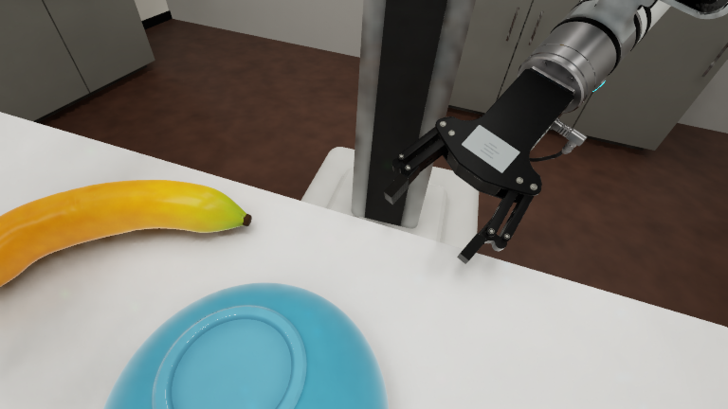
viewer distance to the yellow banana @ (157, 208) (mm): 253
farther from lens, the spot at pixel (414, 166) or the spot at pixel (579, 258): spot at pixel (579, 258)
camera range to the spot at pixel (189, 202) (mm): 257
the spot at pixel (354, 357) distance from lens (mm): 174
